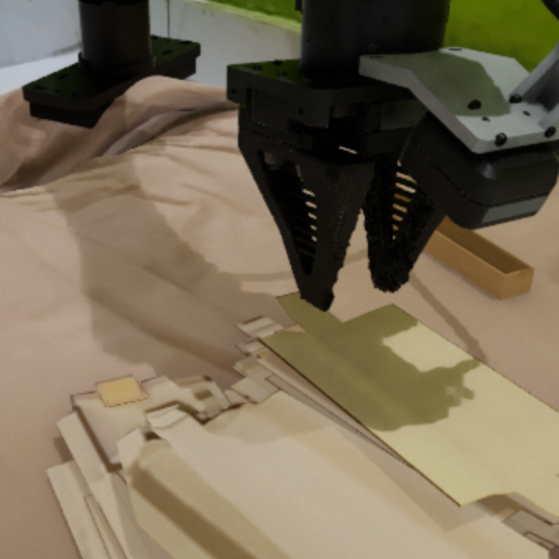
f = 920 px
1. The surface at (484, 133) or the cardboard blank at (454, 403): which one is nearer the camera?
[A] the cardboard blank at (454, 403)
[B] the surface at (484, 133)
B
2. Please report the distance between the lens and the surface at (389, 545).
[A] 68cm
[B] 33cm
B
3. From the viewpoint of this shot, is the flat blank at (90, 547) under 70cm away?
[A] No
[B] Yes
B
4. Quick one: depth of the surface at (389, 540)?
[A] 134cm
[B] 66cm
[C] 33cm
C
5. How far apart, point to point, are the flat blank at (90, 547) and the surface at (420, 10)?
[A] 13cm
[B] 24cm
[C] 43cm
B
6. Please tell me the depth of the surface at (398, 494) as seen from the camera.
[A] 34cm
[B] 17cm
A
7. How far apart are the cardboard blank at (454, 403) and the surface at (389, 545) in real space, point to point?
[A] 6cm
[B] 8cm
B
